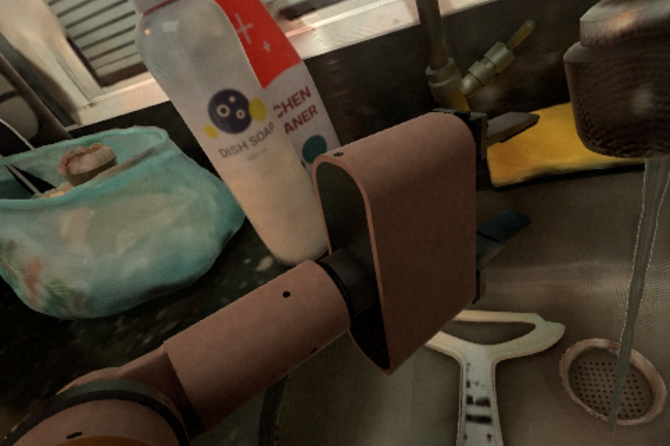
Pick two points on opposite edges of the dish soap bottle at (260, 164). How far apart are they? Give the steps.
True size ≈ 21.0 cm
Edge pixels: (163, 3), (317, 258)
Apparent size = √((317 - 163)² + (258 - 3)²) = 298 px
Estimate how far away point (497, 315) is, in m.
0.390
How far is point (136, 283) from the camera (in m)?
0.326
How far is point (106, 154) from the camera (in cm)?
37.2
